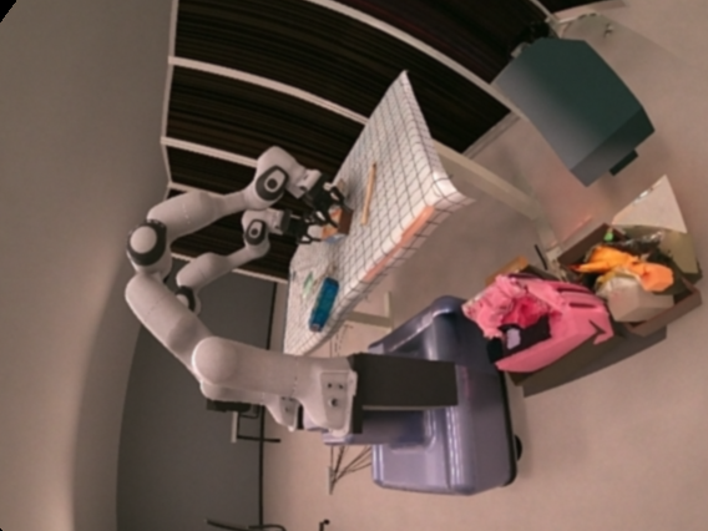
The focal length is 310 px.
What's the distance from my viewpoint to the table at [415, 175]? 71.7 cm
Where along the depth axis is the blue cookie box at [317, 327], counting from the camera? 107.0 cm
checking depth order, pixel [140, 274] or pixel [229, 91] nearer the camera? pixel [140, 274]
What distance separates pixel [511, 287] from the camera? 81.0 cm
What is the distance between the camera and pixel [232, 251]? 206.5 cm
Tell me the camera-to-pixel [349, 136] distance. 154.8 cm
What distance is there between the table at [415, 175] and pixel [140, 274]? 72.1 cm
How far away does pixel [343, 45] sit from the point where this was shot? 106.0 cm
